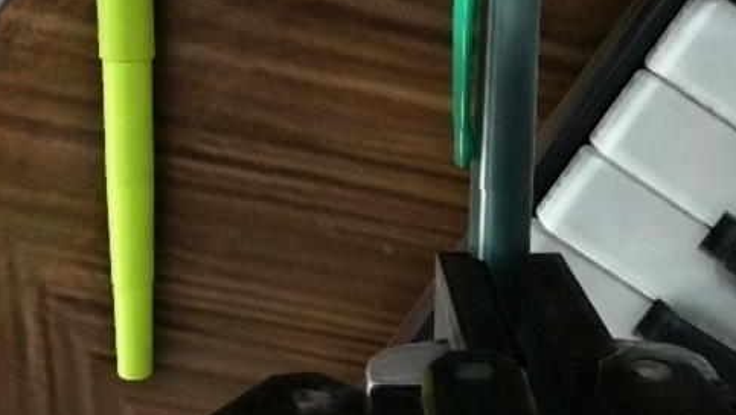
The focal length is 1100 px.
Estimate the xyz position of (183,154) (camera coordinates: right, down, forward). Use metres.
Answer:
(-0.044, -0.013, 0.260)

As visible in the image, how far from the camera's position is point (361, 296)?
27.1cm

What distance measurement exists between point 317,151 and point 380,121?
17 mm

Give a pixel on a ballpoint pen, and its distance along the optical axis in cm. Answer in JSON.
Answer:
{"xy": [503, 131], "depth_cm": 15.7}

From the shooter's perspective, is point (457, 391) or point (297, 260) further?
point (297, 260)

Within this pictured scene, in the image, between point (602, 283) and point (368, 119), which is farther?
point (368, 119)

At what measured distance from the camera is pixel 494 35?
6.03 inches

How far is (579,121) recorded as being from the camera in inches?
8.92

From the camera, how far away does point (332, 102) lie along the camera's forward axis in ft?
0.85

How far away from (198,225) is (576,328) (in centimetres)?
14.1

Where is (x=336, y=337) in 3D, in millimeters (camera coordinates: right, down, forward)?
(-8, 33, 274)

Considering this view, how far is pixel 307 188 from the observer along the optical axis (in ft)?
0.86

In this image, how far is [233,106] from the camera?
0.844 feet

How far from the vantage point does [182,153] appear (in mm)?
260

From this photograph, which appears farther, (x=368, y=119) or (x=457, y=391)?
(x=368, y=119)

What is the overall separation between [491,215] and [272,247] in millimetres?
114

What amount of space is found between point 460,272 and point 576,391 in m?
0.03

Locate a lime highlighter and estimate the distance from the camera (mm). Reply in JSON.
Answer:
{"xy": [119, 92], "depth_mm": 243}

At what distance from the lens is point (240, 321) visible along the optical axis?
0.893 ft
